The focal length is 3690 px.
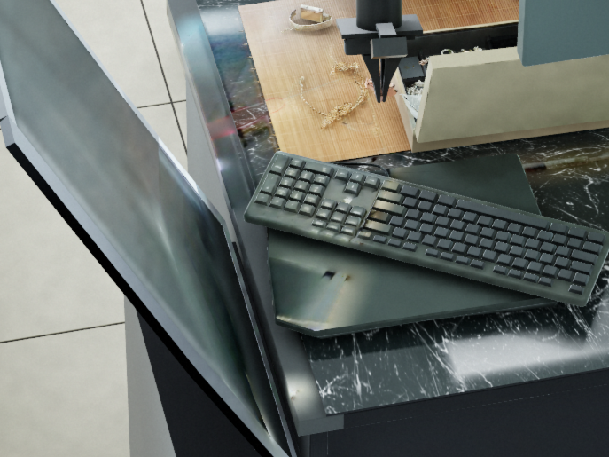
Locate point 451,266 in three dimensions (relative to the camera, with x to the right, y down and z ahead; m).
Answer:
(0.177, 0.046, 4.443)

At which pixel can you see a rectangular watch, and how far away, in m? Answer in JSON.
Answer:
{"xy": [307, 12], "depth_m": 4.804}

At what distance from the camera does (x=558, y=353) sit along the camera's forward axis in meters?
4.405

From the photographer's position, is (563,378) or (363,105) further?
(363,105)

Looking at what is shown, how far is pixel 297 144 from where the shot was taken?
15.263ft

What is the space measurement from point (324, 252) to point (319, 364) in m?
0.161

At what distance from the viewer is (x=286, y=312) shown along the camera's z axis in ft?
14.474

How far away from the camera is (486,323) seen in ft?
14.564

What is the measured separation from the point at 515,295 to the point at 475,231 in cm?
10.3

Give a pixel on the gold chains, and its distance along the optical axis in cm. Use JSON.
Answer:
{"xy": [348, 110], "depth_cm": 468.7}

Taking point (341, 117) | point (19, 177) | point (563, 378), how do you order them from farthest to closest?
1. point (19, 177)
2. point (341, 117)
3. point (563, 378)

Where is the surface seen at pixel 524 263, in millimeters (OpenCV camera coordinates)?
(265, 42, 4444)

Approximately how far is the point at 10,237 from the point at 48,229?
0.060m

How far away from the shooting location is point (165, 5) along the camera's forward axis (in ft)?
19.552

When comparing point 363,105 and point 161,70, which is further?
point 161,70

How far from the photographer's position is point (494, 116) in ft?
15.000

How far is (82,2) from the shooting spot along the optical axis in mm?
5964

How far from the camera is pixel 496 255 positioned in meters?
4.456

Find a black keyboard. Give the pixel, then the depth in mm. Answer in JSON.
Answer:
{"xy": [352, 221], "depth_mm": 4492}

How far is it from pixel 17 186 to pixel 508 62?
1393 millimetres
